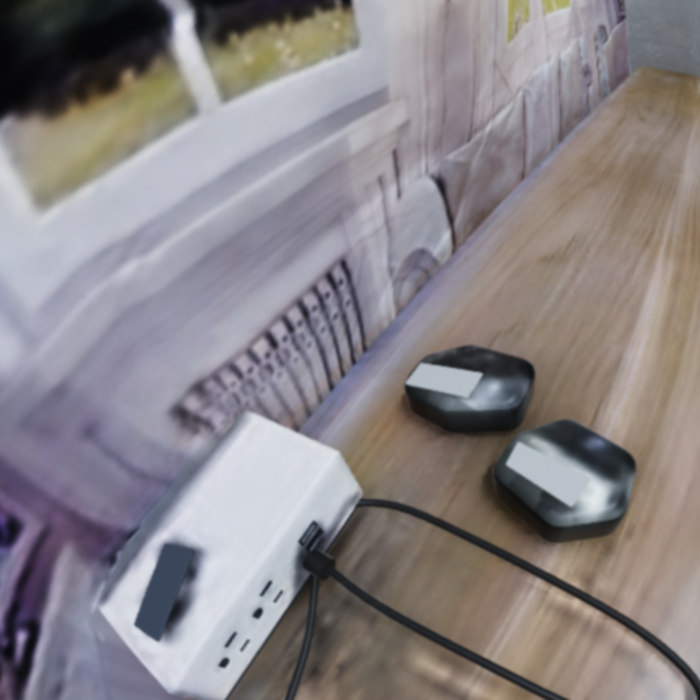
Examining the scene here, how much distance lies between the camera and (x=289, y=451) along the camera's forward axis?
0.730 feet

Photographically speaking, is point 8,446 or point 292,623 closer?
point 8,446

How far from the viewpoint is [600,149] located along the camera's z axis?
50.2cm

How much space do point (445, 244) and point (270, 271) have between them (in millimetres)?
195

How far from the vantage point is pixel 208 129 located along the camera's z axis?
0.176 metres

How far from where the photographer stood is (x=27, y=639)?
160mm

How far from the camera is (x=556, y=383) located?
263 millimetres

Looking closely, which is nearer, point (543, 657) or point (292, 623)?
point (543, 657)

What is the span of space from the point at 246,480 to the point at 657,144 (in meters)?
0.651

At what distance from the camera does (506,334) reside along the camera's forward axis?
0.304 metres

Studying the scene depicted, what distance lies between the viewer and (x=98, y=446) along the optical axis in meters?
0.203

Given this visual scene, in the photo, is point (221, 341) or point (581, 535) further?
point (221, 341)

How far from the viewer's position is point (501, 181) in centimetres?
44.6

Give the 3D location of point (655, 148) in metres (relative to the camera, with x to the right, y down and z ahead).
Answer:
(0.396, -0.291, 0.485)

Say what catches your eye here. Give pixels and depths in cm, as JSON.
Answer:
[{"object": "white box", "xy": [259, 499], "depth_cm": 20.6}]

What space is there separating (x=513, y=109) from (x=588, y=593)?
42.3 cm

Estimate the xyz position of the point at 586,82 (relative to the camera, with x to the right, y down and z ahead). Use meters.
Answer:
(0.405, -0.509, 0.667)

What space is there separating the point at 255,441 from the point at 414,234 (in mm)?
196
